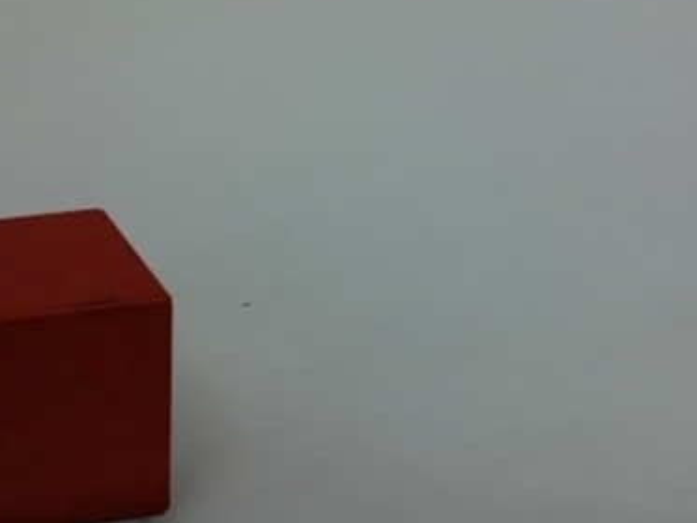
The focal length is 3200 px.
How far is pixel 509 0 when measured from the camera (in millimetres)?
976

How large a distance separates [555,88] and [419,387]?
0.202 meters

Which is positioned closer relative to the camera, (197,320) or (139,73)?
(197,320)

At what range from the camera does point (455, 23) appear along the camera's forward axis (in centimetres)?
95.5

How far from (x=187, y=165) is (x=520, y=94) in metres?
0.110

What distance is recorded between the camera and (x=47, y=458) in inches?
25.56

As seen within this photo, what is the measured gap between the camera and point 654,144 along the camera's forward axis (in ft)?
2.853

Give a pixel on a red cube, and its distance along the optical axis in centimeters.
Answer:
[45, 316], 63.7 centimeters

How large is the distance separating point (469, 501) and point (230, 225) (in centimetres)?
15.6

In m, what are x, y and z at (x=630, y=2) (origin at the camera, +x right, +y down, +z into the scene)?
(0.087, -0.079, 0.978)

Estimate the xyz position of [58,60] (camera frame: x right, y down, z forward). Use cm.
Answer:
(-8.3, -5.7, 91.4)

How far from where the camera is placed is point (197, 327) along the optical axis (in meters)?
0.751

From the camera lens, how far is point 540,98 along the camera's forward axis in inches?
35.42

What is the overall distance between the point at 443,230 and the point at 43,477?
0.188 meters

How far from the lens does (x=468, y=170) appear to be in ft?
2.780

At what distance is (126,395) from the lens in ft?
2.133

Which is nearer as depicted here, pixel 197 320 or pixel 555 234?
pixel 197 320

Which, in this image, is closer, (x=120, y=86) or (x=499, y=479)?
(x=499, y=479)
